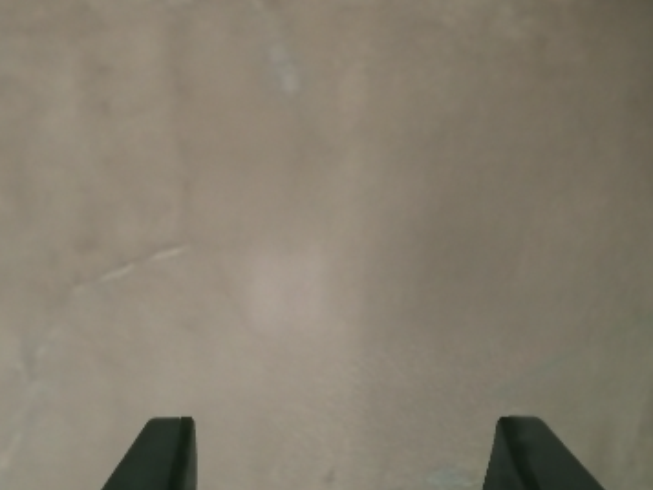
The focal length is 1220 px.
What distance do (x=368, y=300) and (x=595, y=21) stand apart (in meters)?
0.063

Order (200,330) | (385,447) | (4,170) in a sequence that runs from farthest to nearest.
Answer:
(385,447) → (200,330) → (4,170)

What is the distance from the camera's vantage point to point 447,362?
23.1 cm

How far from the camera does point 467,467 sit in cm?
24.6

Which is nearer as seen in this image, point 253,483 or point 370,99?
point 370,99

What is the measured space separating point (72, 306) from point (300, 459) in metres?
0.057

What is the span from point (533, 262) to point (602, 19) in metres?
0.047

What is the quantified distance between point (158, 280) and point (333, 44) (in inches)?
2.06

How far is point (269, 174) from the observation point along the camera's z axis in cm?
20.5

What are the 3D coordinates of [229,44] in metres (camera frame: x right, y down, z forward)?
(-0.015, -0.032, 0.192)

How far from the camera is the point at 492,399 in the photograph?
237 mm

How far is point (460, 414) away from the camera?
0.781ft

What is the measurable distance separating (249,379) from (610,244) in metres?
0.070

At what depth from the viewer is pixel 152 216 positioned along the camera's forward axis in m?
0.206

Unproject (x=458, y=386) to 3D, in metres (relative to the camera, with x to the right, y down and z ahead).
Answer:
(0.025, 0.027, 0.234)

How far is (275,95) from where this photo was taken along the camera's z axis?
197 millimetres

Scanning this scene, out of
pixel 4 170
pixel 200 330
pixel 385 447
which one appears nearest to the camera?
pixel 4 170

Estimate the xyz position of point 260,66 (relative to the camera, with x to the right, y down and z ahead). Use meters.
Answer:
(-0.011, -0.028, 0.194)

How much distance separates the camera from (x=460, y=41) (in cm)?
19.7

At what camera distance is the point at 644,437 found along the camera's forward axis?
24.8 cm

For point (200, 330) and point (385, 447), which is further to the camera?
point (385, 447)

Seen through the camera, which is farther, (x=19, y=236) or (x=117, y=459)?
(x=117, y=459)

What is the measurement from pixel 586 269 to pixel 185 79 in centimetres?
8.2
